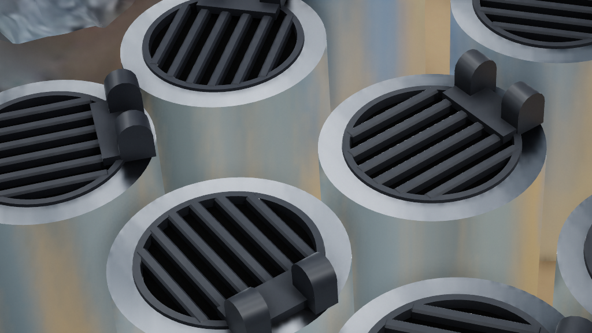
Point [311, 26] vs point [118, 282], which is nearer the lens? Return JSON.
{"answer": "point [118, 282]"}
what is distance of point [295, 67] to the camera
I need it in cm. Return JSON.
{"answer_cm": 58.9}
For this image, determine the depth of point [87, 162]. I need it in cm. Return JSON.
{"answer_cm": 55.0}
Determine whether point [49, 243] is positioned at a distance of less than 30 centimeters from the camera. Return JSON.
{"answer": false}
